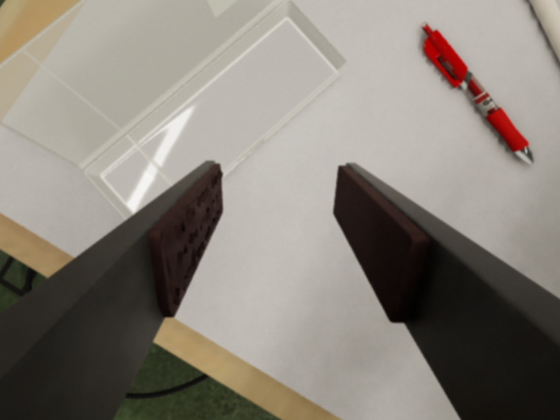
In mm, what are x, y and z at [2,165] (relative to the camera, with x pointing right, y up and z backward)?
(-224, 37, -199)

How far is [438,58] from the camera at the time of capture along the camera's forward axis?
0.230 metres

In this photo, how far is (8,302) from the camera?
807 millimetres

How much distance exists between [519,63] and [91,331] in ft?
1.128

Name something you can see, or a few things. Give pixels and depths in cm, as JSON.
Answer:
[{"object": "red pen", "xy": [438, 45], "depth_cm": 22.0}, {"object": "white cylindrical stick", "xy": [552, 18], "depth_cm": 22.8}]

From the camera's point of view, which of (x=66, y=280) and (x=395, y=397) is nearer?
(x=66, y=280)

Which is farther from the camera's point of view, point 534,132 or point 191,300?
point 534,132

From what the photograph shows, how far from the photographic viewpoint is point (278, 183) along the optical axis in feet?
0.709

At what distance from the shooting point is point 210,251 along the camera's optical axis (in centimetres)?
21.1

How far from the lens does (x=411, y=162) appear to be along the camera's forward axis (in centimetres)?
22.6

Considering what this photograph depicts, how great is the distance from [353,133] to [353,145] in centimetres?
1.0

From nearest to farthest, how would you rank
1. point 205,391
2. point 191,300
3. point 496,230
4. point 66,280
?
point 66,280 < point 191,300 < point 496,230 < point 205,391

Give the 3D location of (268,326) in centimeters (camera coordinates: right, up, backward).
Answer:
(-1.0, -9.5, -21.4)

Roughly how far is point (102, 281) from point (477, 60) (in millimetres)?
314

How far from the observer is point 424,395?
0.223m

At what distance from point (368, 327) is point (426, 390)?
0.231ft

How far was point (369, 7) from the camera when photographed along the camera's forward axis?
0.225m

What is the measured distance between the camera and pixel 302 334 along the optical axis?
0.708 ft
